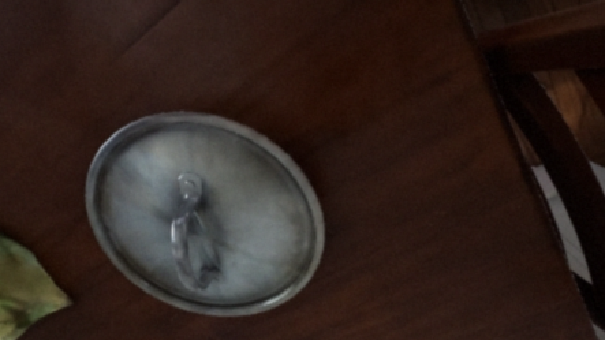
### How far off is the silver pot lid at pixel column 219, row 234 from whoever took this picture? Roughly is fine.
10 in

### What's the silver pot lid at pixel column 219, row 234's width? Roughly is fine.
7 in

